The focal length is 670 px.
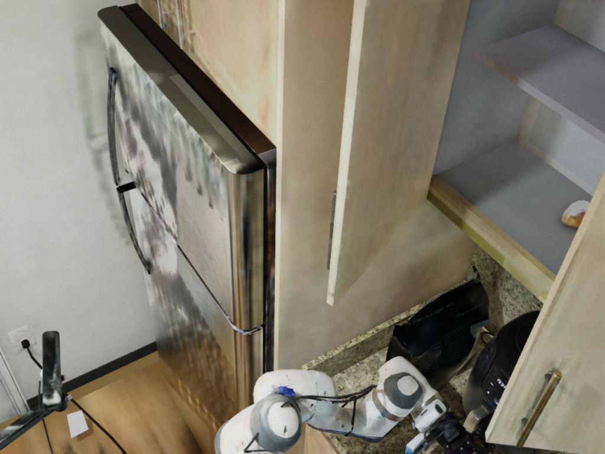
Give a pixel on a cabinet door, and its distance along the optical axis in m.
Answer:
[397, 176], 1.336 m

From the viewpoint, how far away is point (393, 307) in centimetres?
191.4

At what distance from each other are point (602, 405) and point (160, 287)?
4.874ft

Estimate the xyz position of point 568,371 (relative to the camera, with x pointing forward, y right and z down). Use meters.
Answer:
(0.993, 0.391, 0.213)

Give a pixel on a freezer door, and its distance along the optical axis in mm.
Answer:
(212, 184), 1398 mm

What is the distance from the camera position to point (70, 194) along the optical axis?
7.284 ft

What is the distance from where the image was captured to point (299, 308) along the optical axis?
1.636 meters

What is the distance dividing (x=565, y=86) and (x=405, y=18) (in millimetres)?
413

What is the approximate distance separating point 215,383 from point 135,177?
0.657 meters

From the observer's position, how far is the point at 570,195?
152.5 cm

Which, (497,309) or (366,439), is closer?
(366,439)

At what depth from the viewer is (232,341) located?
1.695 m

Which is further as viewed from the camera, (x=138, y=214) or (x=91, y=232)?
(x=91, y=232)

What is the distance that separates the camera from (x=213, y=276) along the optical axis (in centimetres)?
163.1

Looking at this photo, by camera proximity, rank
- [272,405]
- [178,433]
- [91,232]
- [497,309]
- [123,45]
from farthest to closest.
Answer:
[178,433]
[91,232]
[497,309]
[123,45]
[272,405]

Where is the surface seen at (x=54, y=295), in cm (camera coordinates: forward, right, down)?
(246.0, -90.6, 25.1)

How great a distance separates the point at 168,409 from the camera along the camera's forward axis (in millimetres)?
2793

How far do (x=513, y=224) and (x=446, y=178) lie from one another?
0.628 ft

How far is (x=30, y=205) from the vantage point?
85.11 inches
